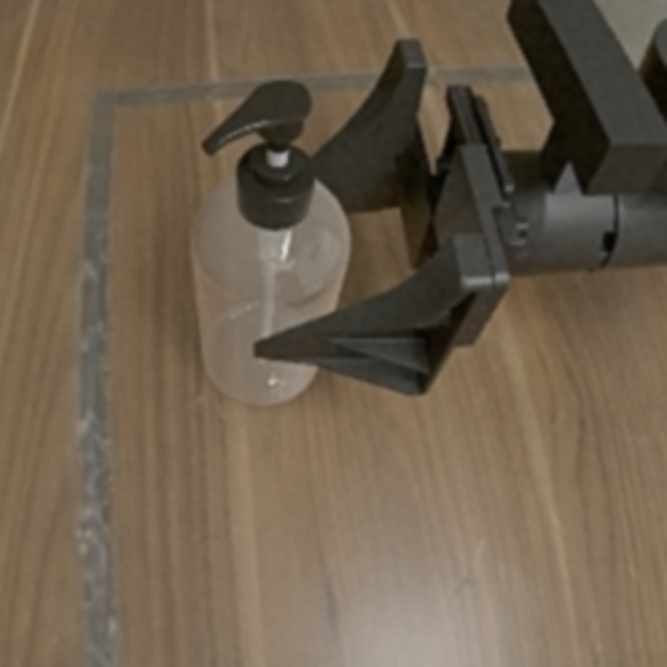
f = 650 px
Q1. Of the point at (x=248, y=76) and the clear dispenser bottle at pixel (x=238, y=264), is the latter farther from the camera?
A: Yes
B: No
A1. B

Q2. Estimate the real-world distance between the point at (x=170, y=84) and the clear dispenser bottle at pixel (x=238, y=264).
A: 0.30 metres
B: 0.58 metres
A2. A

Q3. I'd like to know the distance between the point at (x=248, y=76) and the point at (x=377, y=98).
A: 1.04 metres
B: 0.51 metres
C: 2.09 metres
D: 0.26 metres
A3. D

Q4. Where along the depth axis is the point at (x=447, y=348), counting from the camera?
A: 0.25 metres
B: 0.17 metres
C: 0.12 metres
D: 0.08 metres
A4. A

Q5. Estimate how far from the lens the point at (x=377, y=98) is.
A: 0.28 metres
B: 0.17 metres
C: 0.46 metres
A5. A

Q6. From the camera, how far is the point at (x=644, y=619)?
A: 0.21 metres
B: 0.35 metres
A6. B

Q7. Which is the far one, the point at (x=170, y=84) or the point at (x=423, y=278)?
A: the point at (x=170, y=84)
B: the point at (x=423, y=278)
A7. A

